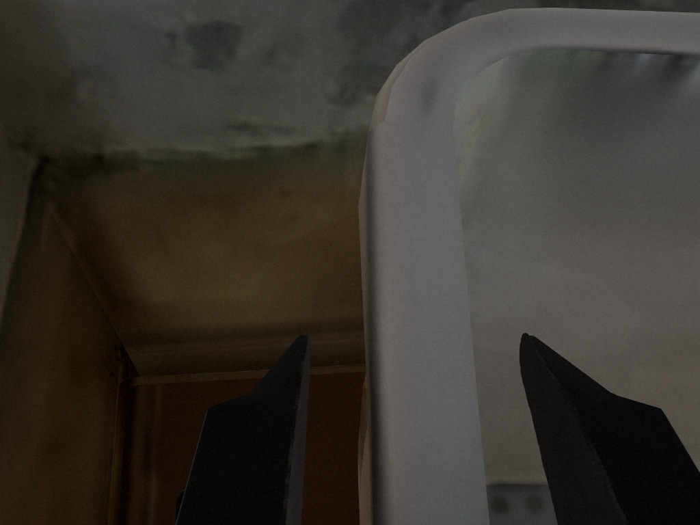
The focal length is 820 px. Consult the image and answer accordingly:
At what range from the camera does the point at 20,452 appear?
0.334 metres

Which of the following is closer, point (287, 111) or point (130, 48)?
point (130, 48)

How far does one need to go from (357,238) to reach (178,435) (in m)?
0.143

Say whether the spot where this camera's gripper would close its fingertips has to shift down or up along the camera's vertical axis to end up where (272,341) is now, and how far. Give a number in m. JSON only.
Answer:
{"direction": "down", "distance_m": 0.033}

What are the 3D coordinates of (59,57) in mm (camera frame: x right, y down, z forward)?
(-105, -74, 296)

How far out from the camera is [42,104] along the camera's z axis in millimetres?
315

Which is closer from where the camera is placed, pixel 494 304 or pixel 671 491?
pixel 671 491

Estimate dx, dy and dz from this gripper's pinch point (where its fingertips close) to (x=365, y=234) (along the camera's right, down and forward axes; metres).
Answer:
(-0.009, -0.020, 0.002)

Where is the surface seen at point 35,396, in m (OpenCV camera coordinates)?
(-0.135, 0.058, 0.351)

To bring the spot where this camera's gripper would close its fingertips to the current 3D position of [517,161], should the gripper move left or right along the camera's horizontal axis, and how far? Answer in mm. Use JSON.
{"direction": "right", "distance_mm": 28}

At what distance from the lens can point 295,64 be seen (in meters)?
0.308

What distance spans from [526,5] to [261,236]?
17.2 cm

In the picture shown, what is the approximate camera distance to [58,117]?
1.054ft

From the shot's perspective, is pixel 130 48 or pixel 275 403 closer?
pixel 275 403

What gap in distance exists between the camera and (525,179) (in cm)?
20.0

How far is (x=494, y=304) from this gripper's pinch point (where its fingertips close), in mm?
112

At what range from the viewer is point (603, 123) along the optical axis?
18.4 cm

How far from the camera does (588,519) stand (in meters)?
0.106

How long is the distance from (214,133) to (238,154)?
0.016 metres

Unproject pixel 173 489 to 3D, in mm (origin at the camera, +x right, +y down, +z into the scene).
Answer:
(-91, 117, 422)

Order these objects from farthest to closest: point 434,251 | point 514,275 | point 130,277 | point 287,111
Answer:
point 130,277
point 287,111
point 514,275
point 434,251

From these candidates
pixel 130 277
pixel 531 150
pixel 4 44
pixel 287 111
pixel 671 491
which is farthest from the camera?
pixel 130 277

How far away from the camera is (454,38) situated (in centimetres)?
16.5

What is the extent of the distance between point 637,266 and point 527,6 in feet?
0.366

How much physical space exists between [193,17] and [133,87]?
0.140 feet

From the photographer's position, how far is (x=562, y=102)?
17.9 centimetres

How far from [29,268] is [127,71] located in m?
0.101
